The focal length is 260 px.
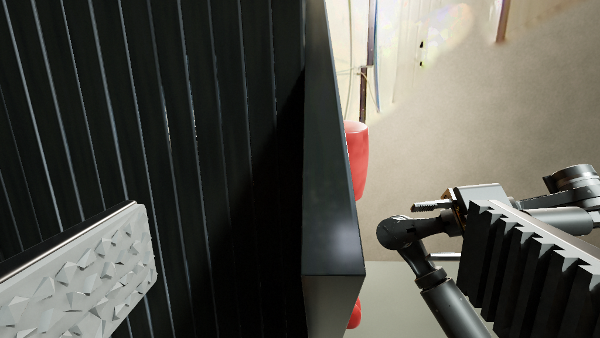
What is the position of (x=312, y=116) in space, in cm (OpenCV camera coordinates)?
(0.5, -2.0, 10.0)

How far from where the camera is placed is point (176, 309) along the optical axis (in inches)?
6.63

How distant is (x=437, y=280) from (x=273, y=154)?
2.001ft

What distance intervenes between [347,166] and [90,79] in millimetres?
145

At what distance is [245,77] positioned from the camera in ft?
0.437

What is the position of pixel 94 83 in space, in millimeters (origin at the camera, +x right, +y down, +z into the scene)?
(-109, -45, 137)

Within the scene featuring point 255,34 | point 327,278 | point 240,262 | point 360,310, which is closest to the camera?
point 327,278

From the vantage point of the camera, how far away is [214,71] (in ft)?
0.439

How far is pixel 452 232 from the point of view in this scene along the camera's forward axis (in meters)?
0.537

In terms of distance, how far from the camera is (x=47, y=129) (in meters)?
0.145

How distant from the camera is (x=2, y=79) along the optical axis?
0.139 meters

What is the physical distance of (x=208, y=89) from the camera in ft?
0.446

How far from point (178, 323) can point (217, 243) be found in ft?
0.217

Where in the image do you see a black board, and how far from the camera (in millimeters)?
[326,280], 61 millimeters

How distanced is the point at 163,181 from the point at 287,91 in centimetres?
8.7

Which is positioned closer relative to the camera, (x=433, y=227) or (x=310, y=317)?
(x=310, y=317)

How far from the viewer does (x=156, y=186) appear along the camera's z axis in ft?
0.490
